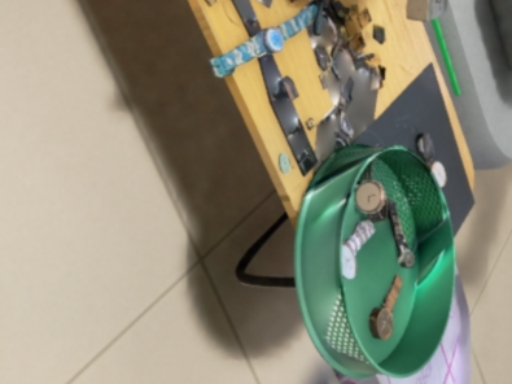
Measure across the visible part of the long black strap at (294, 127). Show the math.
Actual span: about 13.4 cm
Edge pixels: (266, 54), (311, 168)
Span in the image = sqrt((311 - 266)^2 + (168 - 54)^2) = 123 px
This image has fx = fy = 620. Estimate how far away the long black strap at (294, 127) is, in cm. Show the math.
Depth = focal length * actual span / span in the image = 620 * 13.4 / 123 = 67.5 cm
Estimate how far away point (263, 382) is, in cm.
94.4
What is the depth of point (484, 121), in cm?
109.3
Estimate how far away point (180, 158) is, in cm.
86.7
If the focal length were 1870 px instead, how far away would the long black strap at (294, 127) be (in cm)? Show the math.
Depth = focal length * actual span / span in the image = 1870 * 13.4 / 123 = 203.7 cm
